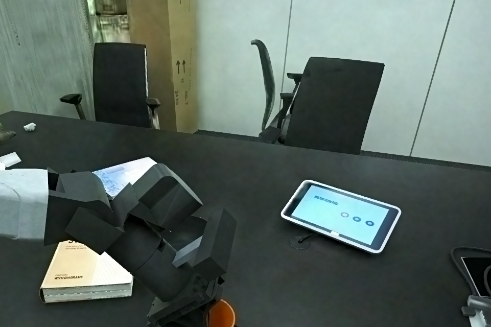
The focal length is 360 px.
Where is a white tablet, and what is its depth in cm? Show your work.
Location: (353, 209)
Edges: (293, 194), (391, 233)
Span in pixels = √((391 - 293)² + (233 - 194)²) = 105 px
Physical span ≈ 26.6 cm
Distance from the camera = focal length · physical span / span in pixels = 360 · 26.6 / 105 = 91.2 cm
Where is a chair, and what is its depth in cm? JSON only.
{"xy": [157, 103], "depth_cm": 216.4}
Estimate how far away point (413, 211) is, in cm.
104.9
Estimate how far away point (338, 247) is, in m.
0.914
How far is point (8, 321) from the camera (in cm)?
72.5
